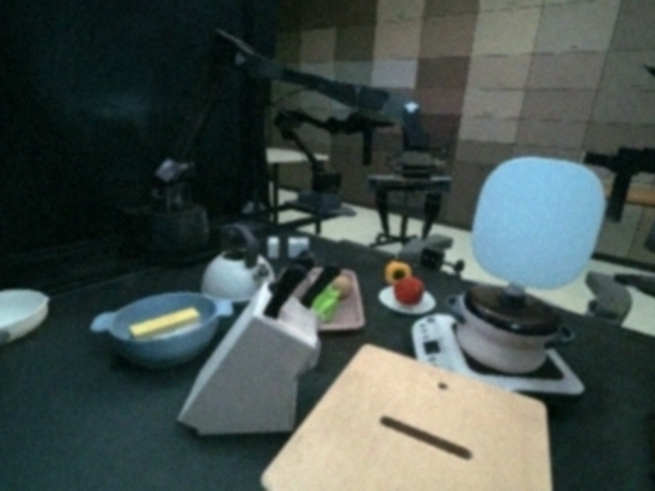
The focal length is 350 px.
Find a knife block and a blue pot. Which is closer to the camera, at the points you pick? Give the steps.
Knife block: pixel (246, 394), depth ≈ 32.3 cm
Blue pot: pixel (120, 321), depth ≈ 43.6 cm
Depths: 32.3 < 43.6
Closer to the camera: knife block
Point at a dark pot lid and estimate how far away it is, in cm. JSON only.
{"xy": [498, 302], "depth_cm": 42.3}
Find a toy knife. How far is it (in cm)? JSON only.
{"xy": [284, 290], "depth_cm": 29.9}
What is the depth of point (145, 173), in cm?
87.0
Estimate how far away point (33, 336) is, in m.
0.462
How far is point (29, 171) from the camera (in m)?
0.665
